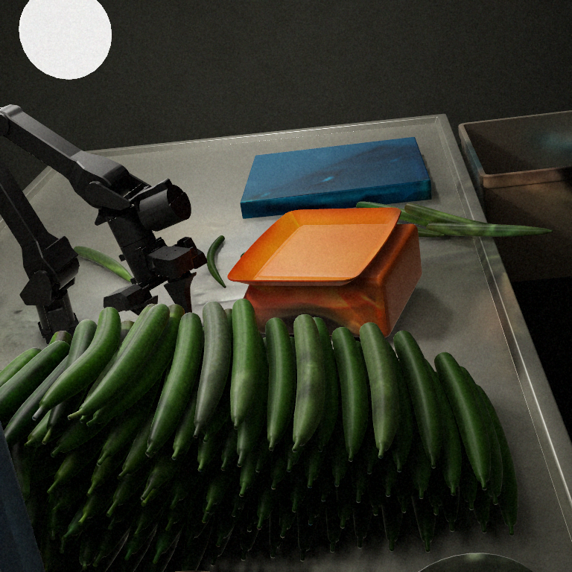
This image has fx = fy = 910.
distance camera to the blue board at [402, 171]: 1.98 m
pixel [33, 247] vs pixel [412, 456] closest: pixel [412, 456]
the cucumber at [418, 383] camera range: 1.04 m
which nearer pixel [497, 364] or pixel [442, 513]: pixel [442, 513]
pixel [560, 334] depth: 2.12 m
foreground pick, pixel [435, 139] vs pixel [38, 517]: pixel [38, 517]
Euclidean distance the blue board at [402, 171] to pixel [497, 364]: 0.79 m
